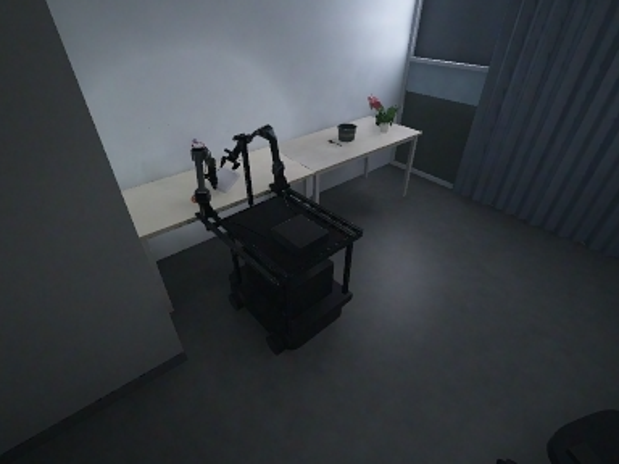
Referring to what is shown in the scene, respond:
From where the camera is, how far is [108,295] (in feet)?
5.035

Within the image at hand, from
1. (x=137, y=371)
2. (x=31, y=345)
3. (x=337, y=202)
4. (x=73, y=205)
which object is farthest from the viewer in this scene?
(x=337, y=202)

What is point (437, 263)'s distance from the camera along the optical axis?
288.1cm

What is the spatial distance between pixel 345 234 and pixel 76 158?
1397mm

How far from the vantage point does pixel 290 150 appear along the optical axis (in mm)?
3007

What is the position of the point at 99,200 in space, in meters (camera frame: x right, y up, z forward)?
(-0.878, 0.133, 1.306)

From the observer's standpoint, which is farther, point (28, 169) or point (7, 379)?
point (7, 379)

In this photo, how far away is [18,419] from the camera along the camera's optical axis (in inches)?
60.49

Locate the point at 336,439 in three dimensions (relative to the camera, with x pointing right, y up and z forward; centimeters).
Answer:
(14.4, -111.4, 174.6)

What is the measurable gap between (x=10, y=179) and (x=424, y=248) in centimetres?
290.3

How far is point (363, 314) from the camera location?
95.19 inches

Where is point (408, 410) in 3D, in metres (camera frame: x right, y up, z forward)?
(0.568, -1.019, 1.877)

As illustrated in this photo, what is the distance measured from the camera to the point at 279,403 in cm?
188.8

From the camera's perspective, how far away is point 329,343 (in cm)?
221.5

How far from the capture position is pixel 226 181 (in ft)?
7.866

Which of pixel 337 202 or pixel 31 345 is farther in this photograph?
pixel 337 202

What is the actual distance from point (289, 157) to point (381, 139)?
978 millimetres

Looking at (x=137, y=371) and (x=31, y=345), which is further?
(x=137, y=371)

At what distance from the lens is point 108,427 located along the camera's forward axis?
1.759 meters

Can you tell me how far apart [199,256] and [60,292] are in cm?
155.1

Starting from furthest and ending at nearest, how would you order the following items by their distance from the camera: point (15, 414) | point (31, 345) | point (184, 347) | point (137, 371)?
1. point (184, 347)
2. point (137, 371)
3. point (15, 414)
4. point (31, 345)

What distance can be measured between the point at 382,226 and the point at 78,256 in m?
2.642

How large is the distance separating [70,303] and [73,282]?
11.6 cm
